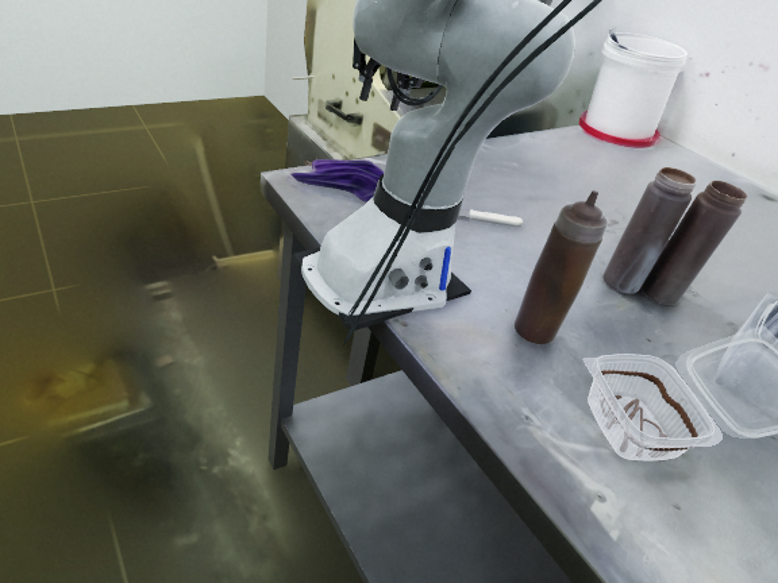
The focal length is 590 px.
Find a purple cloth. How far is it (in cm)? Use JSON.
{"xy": [362, 181], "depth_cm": 107.2}
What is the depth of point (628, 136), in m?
1.363
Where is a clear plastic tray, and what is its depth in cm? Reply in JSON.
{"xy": [734, 396], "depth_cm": 67.1}
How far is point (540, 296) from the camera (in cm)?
74.3
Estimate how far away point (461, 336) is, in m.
0.783
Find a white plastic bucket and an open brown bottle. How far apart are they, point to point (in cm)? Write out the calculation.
White plastic bucket: pixel (638, 73), depth ≈ 128.9 cm
Open brown bottle: pixel (715, 223), depth ≈ 80.0 cm
Gap in the image plane ≈ 40.7 cm
Depth gap = 128.9 − 80.0 = 48.9 cm
Straight-line distance = √(gap in the image plane² + depth gap²) = √(40.7² + 48.9²) = 63.6 cm
